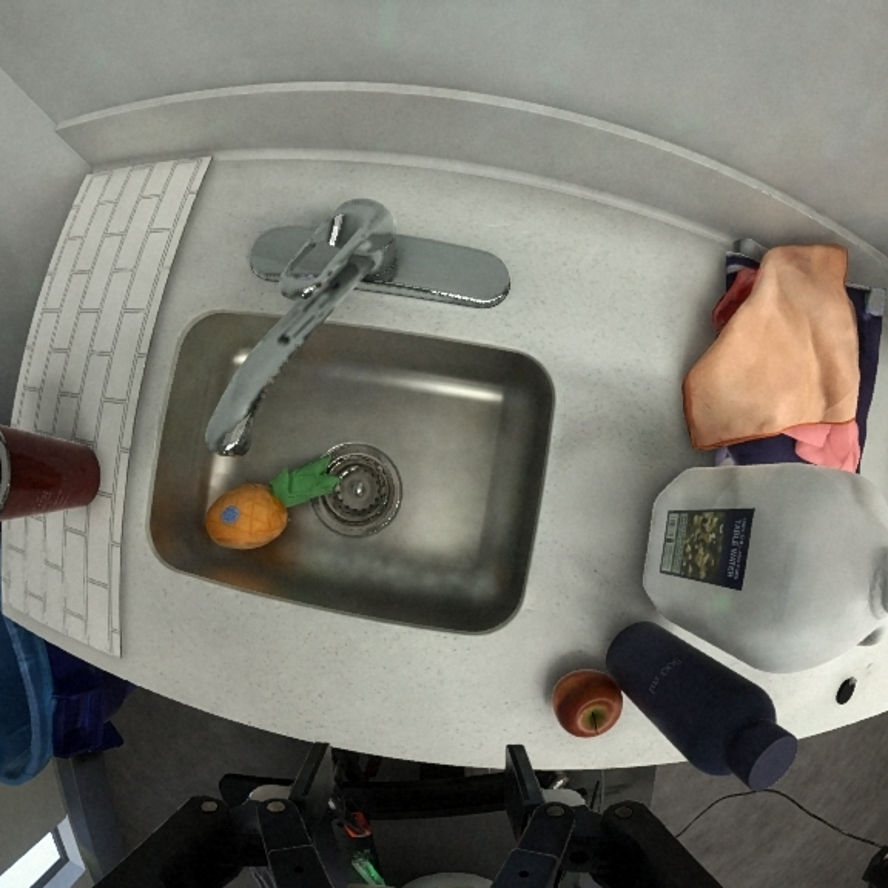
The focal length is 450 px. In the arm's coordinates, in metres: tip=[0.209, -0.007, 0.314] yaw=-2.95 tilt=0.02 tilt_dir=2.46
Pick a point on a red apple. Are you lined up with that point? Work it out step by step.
Red apple: pixel (580, 697)
Going straight down, the gripper lands at: (423, 564)
Offset right in the image ~ 0.136 m
Offset up in the image ~ -0.087 m
Image right, in the arm's axes = (cos(yaw), sin(yaw)) = (cos(-2.95), sin(-2.95)) = (-0.982, -0.190)
Image up, in the arm's axes = (-sin(yaw), cos(yaw)) = (0.190, -0.982)
Move = offset right * image right + offset up * image up = 0.136 * (-0.982, -0.190) + (-0.087) * (0.190, -0.982) = (-0.150, 0.060) m
Goal = tip + move = (0.209, -0.007) + (-0.150, 0.060) = (0.059, 0.053) m
Distance to move = sqrt((-0.150)**2 + 0.060**2) = 0.162 m
Lined up (within 0.02 m)? 0.162 >= 0.02, so no
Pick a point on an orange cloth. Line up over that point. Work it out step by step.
Orange cloth: pixel (771, 376)
Going straight down, the gripper lands at: (423, 564)
Offset right in the image ~ 0.332 m
Offset up in the image ~ 0.195 m
Image right, in the arm's axes = (cos(yaw), sin(yaw)) = (cos(-2.95), sin(-2.95)) = (-0.982, -0.190)
Image up, in the arm's axes = (-sin(yaw), cos(yaw)) = (0.190, -0.982)
Move = offset right * image right + offset up * image up = 0.332 * (-0.982, -0.190) + 0.195 * (0.190, -0.982) = (-0.289, -0.255) m
Goal = tip + move = (0.209, -0.007) + (-0.289, -0.255) = (-0.080, -0.262) m
Distance to move = sqrt((-0.289)**2 + (-0.255)**2) = 0.385 m
Already lined up (within 0.02 m)? 0.385 >= 0.02, so no
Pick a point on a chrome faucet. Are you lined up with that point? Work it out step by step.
Chrome faucet: pixel (352, 222)
Going straight down, the gripper lands at: (423, 564)
Offset right in the image ~ -0.052 m
Offset up in the image ~ 0.295 m
Image right, in the arm's axes = (cos(yaw), sin(yaw)) = (cos(-2.95), sin(-2.95)) = (-0.982, -0.190)
Image up, in the arm's axes = (-sin(yaw), cos(yaw)) = (0.190, -0.982)
Move = offset right * image right + offset up * image up = -0.052 * (-0.982, -0.190) + 0.295 * (0.190, -0.982) = (0.107, -0.280) m
Goal = tip + move = (0.209, -0.007) + (0.107, -0.280) = (0.316, -0.287) m
Distance to move = sqrt(0.107**2 + (-0.280)**2) = 0.300 m
Lined up (within 0.02 m)? 0.300 >= 0.02, so no
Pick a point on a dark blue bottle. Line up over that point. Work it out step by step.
Dark blue bottle: pixel (659, 668)
Going straight down, the gripper lands at: (423, 564)
Offset right in the image ~ 0.187 m
Offset up in the image ~ -0.049 m
Image right, in the arm's axes = (cos(yaw), sin(yaw)) = (cos(-2.95), sin(-2.95)) = (-0.982, -0.190)
Image up, in the arm's axes = (-sin(yaw), cos(yaw)) = (0.190, -0.982)
Move = offset right * image right + offset up * image up = 0.187 * (-0.982, -0.190) + (-0.049) * (0.190, -0.982) = (-0.193, 0.013) m
Goal = tip + move = (0.209, -0.007) + (-0.193, 0.013) = (0.016, 0.006) m
Distance to move = sqrt((-0.193)**2 + 0.013**2) = 0.193 m
Already lined up (within 0.02 m)? 0.193 >= 0.02, so no
